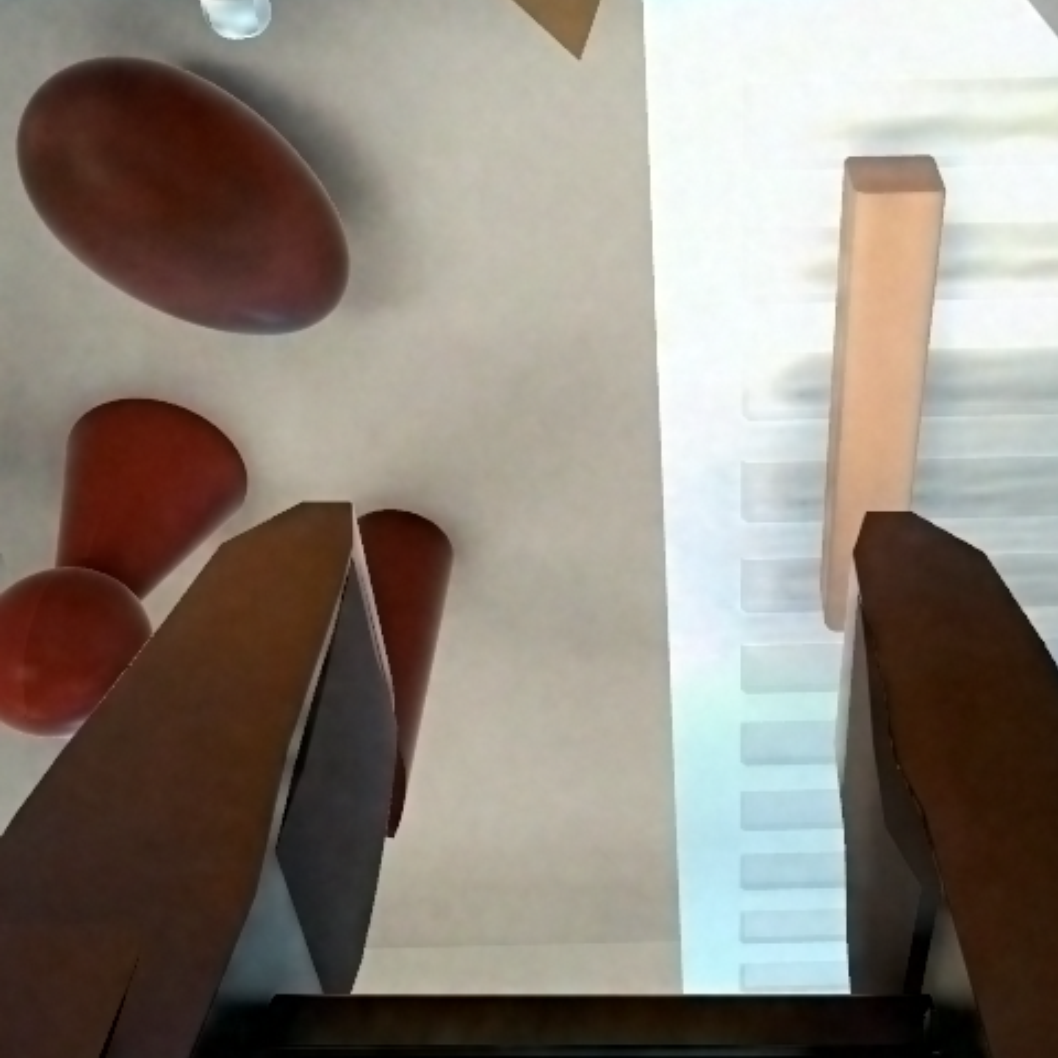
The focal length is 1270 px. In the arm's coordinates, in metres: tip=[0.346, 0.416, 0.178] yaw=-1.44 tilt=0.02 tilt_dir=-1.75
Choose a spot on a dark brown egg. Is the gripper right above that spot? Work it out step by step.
Dark brown egg: pixel (159, 162)
Where the gripper would land: (649, 26)
Error right in the image ≈ -0.079 m
Error up in the image ≈ -0.009 m
Image right, in the arm's axes = (cos(yaw), sin(yaw)) = (cos(-1.44), sin(-1.44)) = (0.130, -0.991)
Image up, in the arm's axes = (-sin(yaw), cos(yaw)) = (0.991, 0.130)
Move = error right × image right + error up × image up = -0.079 × (0.130, -0.991) + (-0.009) × (0.991, 0.130) = (-0.019, 0.077) m
Goal = tip + move = (0.346, 0.416) + (-0.019, 0.077) = (0.327, 0.493) m
Distance to move = √((-0.019)² + 0.077²) = 0.079 m
Lined up (within 0.02 m)? 0.079 ≥ 0.02, so no
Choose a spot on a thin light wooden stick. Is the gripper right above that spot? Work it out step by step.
Thin light wooden stick: pixel (876, 201)
Where the gripper would land: (649, 26)
Error right in the image ≈ 0.026 m
Error up in the image ≈ 0.017 m (as if seen from straight overhead; perspective puts the point's pixel below the landing spot)
Image right, in the arm's axes = (cos(yaw), sin(yaw)) = (cos(-1.44), sin(-1.44)) = (0.130, -0.991)
Image up, in the arm's axes = (-sin(yaw), cos(yaw)) = (0.991, 0.130)
Move = error right × image right + error up × image up = 0.026 × (0.130, -0.991) + 0.017 × (0.991, 0.130) = (0.020, -0.024) m
Goal = tip + move = (0.346, 0.416) + (0.020, -0.024) = (0.366, 0.392) m
Distance to move = √(0.020² + (-0.024)²) = 0.031 m
Lined up (within 0.02 m)? 0.031 ≥ 0.02, so no
